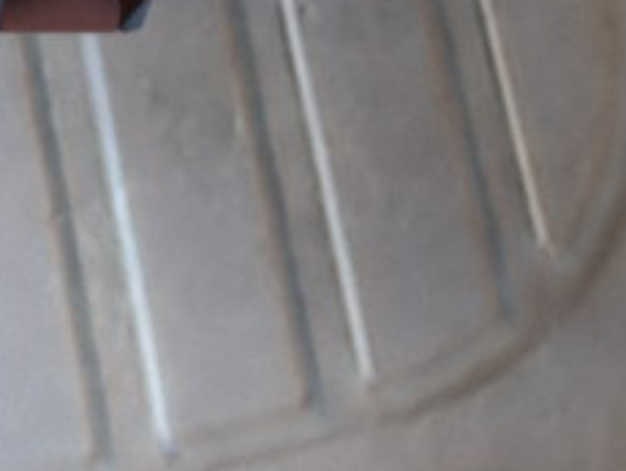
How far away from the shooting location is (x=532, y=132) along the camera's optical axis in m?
0.51

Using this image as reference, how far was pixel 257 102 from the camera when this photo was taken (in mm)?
494

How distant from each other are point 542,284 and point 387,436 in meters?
0.06

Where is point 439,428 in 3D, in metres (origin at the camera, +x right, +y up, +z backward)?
(0.031, -0.048, -0.483)

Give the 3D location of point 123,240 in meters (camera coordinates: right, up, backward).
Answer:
(-0.047, -0.001, -0.478)

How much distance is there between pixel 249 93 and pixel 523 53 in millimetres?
76

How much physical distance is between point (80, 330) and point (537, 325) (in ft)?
0.39

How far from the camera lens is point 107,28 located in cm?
35.3

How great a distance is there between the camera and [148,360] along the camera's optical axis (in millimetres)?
472

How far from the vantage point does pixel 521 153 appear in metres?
0.51

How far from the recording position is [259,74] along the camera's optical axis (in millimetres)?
496

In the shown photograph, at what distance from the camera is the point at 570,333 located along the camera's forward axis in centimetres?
49.7

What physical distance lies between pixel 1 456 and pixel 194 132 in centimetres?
9.6

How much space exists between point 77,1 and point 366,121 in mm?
161

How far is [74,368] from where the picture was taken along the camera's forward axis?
1.530 ft

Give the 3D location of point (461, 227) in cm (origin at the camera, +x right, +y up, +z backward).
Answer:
(3.8, 0.2, -49.6)

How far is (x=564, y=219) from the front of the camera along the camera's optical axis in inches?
19.80
